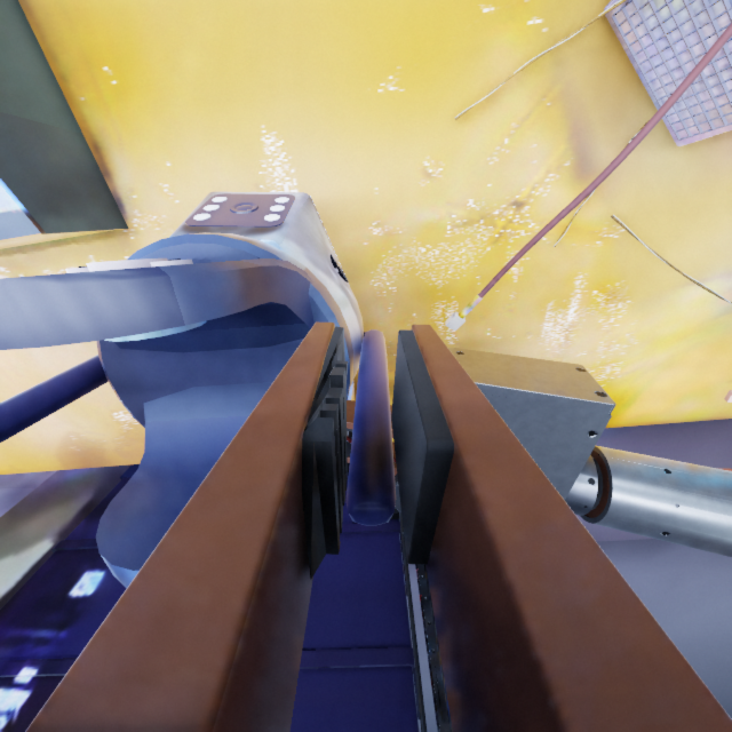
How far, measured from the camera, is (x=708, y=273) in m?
0.219

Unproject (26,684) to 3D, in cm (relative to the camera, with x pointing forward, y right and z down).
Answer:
(68.7, -82.5, 77.5)

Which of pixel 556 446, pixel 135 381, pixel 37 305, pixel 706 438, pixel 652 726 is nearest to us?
pixel 652 726

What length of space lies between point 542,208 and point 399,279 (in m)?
0.110

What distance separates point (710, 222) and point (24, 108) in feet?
1.427

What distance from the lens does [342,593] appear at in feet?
2.565

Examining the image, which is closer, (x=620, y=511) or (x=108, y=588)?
(x=620, y=511)

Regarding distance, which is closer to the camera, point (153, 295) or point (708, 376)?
point (153, 295)

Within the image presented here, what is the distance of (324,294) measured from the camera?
11.0cm

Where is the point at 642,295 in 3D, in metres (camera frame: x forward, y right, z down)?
(0.228, 0.223, -0.057)

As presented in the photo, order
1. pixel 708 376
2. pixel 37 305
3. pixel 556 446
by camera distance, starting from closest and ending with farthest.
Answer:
pixel 37 305 < pixel 556 446 < pixel 708 376

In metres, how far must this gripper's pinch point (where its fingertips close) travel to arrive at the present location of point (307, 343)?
0.021

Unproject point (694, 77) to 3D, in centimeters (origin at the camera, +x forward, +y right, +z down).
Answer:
(9.8, 11.4, -10.0)

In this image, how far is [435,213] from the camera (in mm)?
201

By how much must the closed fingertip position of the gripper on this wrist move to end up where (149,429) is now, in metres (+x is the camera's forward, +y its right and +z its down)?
(0.051, -0.093, 0.024)

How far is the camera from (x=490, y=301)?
23.1 centimetres

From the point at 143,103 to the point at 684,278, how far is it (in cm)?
40.1

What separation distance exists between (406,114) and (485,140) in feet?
0.174

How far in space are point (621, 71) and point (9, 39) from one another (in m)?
0.338

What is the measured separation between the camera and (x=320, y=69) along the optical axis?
6.56 inches

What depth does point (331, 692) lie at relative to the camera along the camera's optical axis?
24.46 inches

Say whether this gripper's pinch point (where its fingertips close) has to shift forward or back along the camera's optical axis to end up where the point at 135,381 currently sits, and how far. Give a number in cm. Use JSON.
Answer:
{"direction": "forward", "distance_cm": 5.2}

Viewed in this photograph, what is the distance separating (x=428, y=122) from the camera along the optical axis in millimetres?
178

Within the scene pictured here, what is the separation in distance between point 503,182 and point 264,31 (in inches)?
6.58

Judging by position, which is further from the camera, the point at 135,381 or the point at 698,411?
the point at 698,411

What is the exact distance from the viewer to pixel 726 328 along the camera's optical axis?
24.0 cm

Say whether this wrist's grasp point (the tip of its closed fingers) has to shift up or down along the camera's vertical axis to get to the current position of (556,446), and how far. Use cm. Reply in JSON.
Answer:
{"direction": "down", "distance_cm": 4.1}
